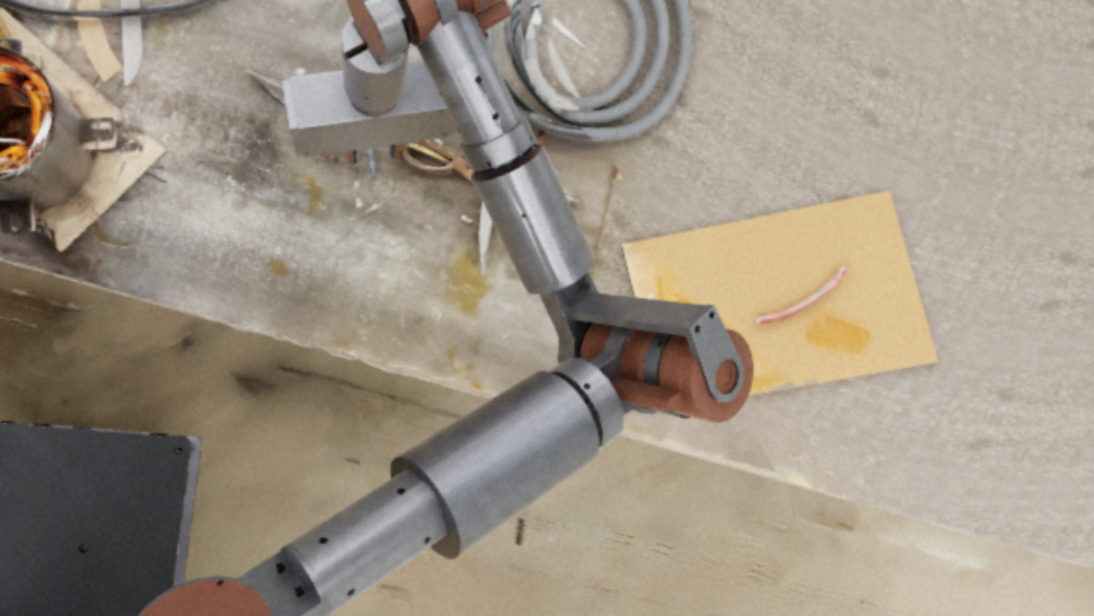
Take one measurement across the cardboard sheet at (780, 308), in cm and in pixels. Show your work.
Actual size ≈ 18.2 cm
Opposite edges: (762, 217), (796, 386)
Apparent size = √((796 - 762)² + (386 - 217)²) = 172 px
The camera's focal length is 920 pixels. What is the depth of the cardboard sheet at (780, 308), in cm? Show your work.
Depth = focal length × actual size / apparent size = 920 × 18.2 / 172 = 97.3 cm
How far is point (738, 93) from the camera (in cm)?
100.6
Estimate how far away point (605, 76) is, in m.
0.99
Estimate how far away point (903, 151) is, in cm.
102.1
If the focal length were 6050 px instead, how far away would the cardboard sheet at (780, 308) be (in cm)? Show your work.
Depth = focal length × actual size / apparent size = 6050 × 18.2 / 172 = 640.2 cm
